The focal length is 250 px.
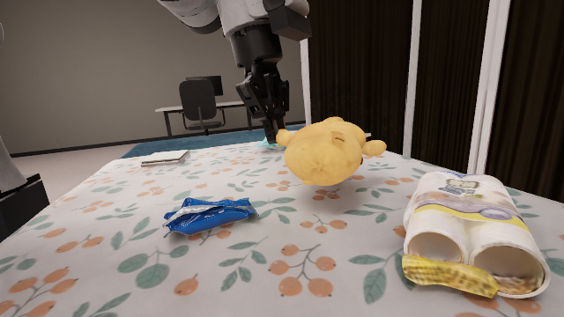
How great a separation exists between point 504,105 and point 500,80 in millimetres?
72

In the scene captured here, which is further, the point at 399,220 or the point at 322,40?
the point at 322,40

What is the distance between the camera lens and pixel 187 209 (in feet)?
1.05

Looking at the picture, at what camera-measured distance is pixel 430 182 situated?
30.9 centimetres

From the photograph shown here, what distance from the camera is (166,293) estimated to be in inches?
9.00

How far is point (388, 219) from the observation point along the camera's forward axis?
1.061 feet

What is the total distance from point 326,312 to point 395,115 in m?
1.25

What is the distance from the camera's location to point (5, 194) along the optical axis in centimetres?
52.2

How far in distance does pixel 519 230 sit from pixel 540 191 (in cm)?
62.0

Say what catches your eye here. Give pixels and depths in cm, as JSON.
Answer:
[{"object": "orange plush toy", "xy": [320, 163], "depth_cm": 29.5}, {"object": "kitchen scale", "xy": [166, 158], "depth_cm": 65.9}, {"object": "blue snack packet", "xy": [194, 220], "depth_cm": 31.5}]

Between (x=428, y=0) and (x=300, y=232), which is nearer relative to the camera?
(x=300, y=232)

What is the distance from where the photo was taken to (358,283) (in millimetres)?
224

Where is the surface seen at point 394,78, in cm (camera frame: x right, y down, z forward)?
(54.4, -38.6, 123.1)

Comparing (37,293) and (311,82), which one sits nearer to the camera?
(37,293)

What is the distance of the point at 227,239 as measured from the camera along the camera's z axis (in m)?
0.30

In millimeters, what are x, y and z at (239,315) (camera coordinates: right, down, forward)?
(-34, 124, 201)

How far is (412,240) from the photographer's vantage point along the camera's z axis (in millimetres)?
251

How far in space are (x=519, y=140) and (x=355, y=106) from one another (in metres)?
0.69
